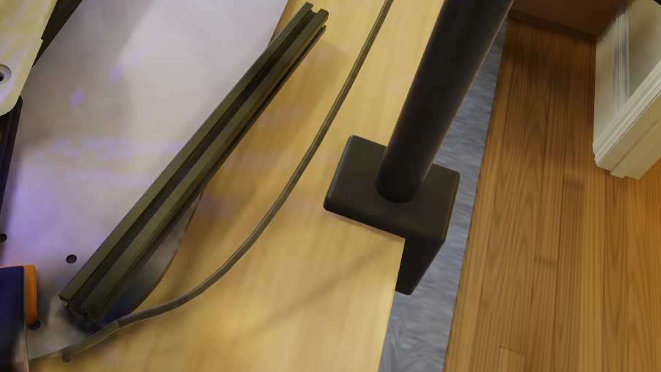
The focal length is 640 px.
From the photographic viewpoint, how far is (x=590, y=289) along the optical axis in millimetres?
1314

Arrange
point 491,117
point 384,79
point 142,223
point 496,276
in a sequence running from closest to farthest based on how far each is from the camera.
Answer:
1. point 142,223
2. point 384,79
3. point 496,276
4. point 491,117

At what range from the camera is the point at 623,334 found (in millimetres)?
1267

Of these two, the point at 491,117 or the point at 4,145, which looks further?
the point at 491,117

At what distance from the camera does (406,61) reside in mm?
493

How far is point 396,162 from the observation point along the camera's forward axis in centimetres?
37.6

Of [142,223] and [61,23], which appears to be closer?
[142,223]

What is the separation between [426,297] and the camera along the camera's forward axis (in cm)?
123.6

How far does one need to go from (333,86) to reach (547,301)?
0.973 meters

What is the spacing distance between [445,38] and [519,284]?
3.548ft

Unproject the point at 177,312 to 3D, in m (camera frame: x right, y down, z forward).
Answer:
(-0.084, 0.069, 0.353)

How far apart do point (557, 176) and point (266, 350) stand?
49.51 inches

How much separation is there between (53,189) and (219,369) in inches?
5.68

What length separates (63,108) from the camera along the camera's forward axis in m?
0.409

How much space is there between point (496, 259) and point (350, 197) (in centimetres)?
98.5

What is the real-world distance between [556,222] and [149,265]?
1196 millimetres

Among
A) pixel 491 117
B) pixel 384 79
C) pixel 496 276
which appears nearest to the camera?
pixel 384 79

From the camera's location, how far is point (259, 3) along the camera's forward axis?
49.3cm

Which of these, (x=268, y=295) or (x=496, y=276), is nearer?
(x=268, y=295)

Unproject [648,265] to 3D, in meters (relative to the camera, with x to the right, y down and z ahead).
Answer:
(0.684, 0.171, 1.372)

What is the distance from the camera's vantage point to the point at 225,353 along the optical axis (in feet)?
1.130

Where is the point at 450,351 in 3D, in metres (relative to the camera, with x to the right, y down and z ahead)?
(0.224, 0.308, 1.187)

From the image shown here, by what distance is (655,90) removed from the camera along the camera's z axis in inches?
51.78
